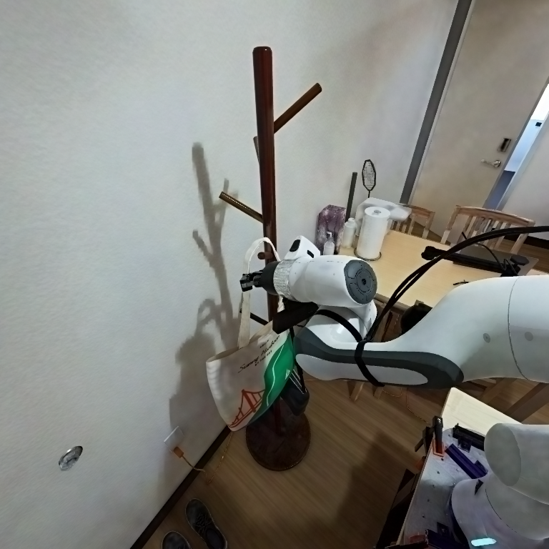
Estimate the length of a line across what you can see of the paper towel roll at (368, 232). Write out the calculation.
Physical span ≈ 13.4 cm
Edge pixels: (360, 231), (383, 236)
Apparent span = √((383 - 360)² + (236 - 231)²) = 24 px
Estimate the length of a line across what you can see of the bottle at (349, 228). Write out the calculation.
Physical span ≈ 19.6 cm
Edge pixels: (346, 248), (352, 218)
Apparent span = √((352 - 346)² + (248 - 218)²) = 31 px
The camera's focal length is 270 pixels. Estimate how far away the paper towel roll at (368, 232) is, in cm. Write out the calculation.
Distance from the camera = focal length · physical span / apparent span = 270 · 13.4 / 24 = 150.8 cm
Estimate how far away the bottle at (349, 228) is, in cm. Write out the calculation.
Distance from the camera = focal length · physical span / apparent span = 270 · 19.6 / 31 = 170.7 cm
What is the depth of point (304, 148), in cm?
117.6
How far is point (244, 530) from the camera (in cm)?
126.4
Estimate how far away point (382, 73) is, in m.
1.606
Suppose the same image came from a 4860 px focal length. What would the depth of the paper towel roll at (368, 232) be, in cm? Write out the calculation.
Distance from the camera = focal length · physical span / apparent span = 4860 · 13.4 / 24 = 2713.5 cm
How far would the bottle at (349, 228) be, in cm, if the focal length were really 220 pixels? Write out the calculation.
Distance from the camera = focal length · physical span / apparent span = 220 · 19.6 / 31 = 139.1 cm
